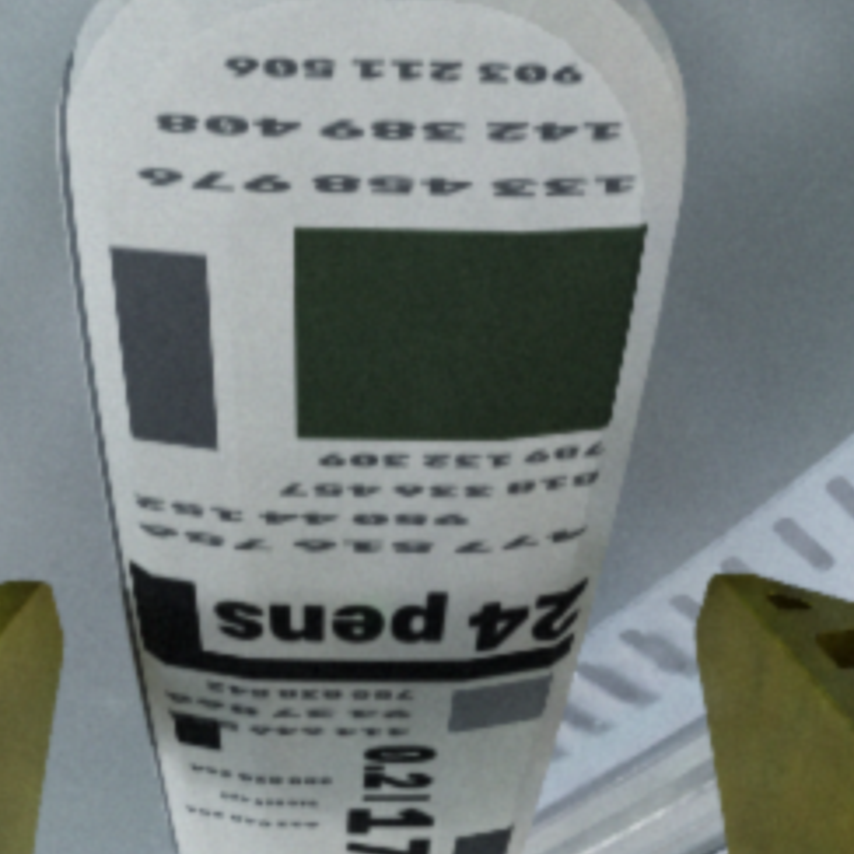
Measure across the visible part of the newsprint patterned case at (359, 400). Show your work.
Real size ~ 5.7 cm
Endpoints: (87, 400), (639, 400)
Size in pixels = 639 - 87 = 552 px
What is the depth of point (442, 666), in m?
0.12
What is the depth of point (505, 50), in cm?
8.3
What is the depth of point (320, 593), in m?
0.12
